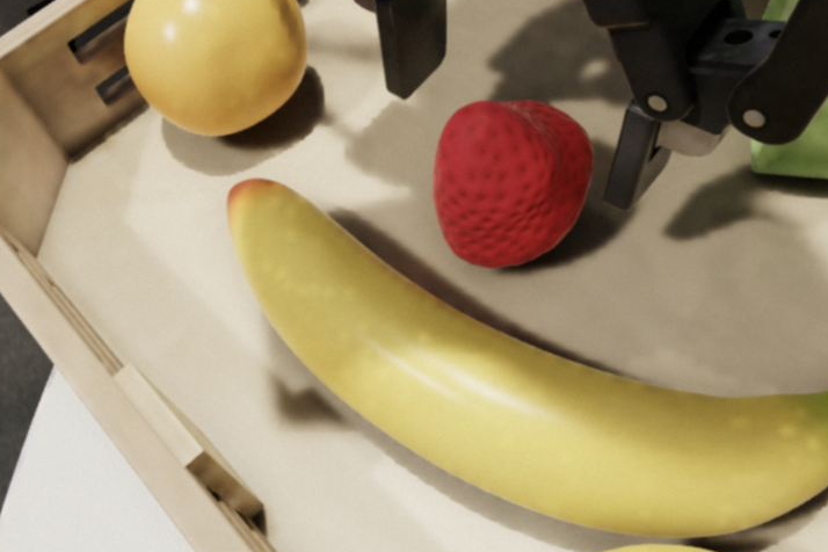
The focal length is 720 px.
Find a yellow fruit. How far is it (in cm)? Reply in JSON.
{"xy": [229, 58], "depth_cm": 22.5}
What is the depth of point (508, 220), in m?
0.193
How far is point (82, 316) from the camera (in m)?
0.235
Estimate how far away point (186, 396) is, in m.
0.215
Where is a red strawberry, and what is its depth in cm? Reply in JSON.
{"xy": [486, 207], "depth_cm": 19.2}
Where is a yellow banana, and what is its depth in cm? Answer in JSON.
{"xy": [759, 464], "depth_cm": 15.0}
